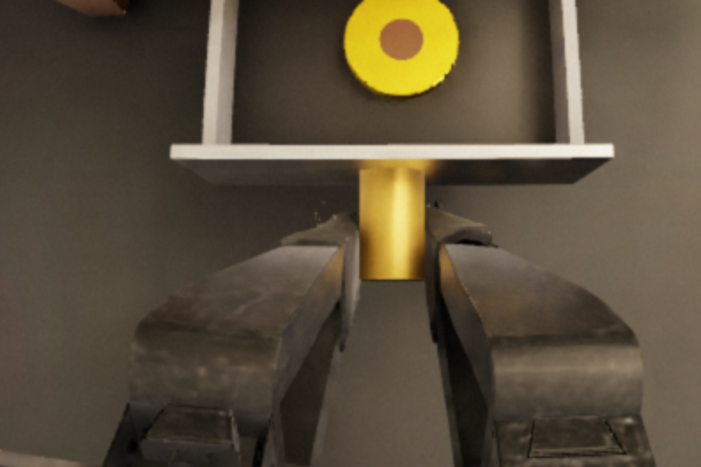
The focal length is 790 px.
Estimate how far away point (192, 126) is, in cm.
23.3
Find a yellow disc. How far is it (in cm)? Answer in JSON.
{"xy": [422, 32], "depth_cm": 17.9}
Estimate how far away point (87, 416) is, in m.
0.213
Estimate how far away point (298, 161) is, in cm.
14.8
